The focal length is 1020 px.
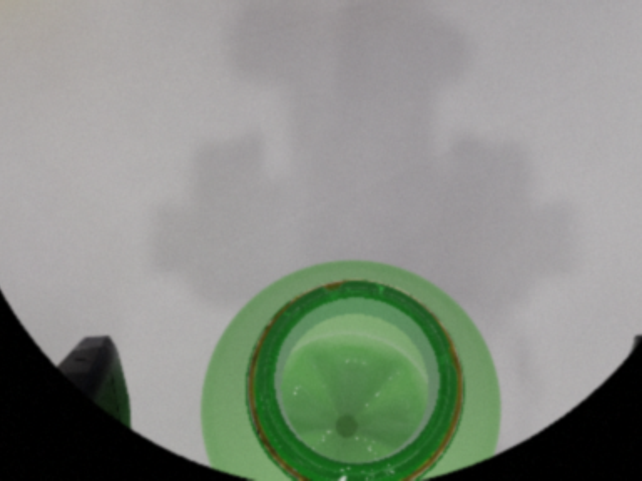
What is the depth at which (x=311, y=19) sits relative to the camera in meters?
0.403

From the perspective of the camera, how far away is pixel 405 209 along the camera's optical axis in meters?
0.387

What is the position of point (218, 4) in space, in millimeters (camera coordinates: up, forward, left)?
(94, 405, 41)

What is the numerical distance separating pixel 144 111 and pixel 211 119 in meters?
0.026

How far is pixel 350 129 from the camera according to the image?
394mm

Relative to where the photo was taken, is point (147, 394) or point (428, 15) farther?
point (428, 15)

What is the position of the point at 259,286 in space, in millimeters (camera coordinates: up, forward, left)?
(-17, 382, 23)

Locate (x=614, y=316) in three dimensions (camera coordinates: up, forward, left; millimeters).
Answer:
(-28, 377, -109)

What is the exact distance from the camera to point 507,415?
0.371 metres

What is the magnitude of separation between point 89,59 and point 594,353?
0.734 ft

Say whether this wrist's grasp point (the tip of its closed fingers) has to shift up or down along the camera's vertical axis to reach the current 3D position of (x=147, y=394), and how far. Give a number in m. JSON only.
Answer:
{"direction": "down", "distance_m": 0.035}

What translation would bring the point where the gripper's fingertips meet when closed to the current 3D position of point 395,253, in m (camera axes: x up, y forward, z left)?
(0.016, 0.245, -0.021)

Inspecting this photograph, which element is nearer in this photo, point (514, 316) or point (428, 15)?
point (514, 316)

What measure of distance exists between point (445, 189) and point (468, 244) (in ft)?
0.075

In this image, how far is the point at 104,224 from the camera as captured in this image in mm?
388

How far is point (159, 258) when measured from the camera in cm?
38.5

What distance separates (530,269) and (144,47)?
17.3cm

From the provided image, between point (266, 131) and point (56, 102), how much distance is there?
3.26 inches

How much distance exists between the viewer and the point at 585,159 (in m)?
0.390

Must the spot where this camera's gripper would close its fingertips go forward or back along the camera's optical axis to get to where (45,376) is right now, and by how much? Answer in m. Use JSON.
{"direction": "back", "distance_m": 0.121}

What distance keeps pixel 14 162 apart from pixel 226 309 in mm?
100

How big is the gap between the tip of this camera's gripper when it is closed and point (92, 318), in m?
0.259

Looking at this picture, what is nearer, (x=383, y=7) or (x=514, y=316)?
(x=514, y=316)

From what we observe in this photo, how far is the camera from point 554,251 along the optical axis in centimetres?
38.3

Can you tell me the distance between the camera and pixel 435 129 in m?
0.393
